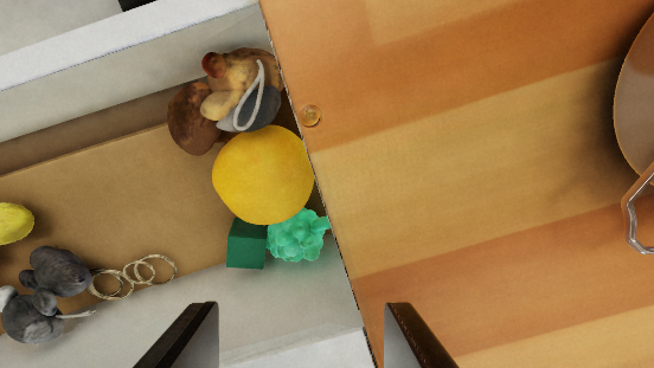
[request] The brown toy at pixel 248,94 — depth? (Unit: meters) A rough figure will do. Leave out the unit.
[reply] 0.13
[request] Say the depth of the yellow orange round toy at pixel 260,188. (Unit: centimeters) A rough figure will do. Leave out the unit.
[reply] 14
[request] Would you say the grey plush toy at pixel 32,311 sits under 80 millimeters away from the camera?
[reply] No
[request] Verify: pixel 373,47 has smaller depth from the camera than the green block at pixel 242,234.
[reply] Yes
